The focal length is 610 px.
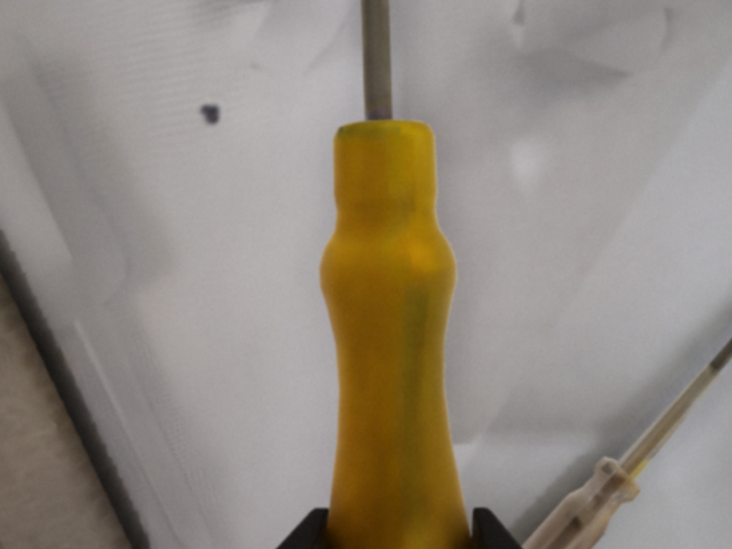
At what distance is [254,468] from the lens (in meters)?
0.15

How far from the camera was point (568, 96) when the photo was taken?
0.13m

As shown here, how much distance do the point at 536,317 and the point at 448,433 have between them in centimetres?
4.8

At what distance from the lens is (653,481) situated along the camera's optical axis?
0.484 ft

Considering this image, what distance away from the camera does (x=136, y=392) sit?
151 mm

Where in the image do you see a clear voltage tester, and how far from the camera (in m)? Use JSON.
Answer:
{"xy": [585, 509], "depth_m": 0.140}

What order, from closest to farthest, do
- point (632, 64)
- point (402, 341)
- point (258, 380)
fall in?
point (402, 341) < point (632, 64) < point (258, 380)

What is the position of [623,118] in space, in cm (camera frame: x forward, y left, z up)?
(13.0, -5.7, 3.5)

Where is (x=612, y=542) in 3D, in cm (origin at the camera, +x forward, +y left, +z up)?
(15.2, -6.2, -6.7)

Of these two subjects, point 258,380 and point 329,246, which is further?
point 258,380

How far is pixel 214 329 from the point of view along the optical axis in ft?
0.48

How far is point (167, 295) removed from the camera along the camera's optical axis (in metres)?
0.14

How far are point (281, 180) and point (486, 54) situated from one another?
0.05m

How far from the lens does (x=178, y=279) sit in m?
0.14

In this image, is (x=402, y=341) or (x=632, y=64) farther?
(x=632, y=64)

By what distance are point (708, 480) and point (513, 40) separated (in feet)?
0.38

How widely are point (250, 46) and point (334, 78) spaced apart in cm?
1.9

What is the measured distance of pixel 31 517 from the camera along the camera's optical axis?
15.1 cm
